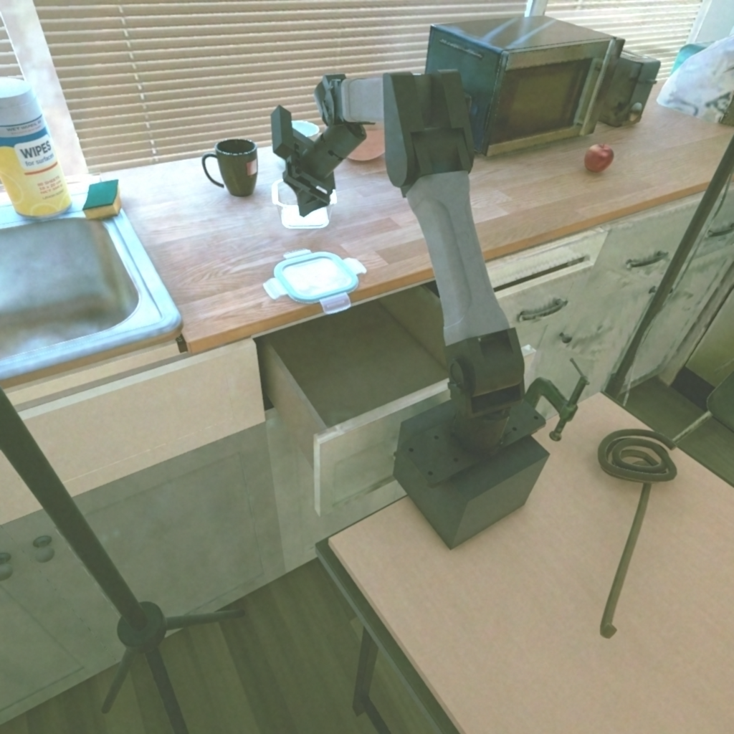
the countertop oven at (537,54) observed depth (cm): 121
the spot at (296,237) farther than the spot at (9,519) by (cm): 22
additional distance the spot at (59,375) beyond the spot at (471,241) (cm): 12
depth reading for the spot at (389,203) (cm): 113
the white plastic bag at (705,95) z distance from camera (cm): 163
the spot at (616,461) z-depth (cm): 78
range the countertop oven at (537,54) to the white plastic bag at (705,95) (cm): 80
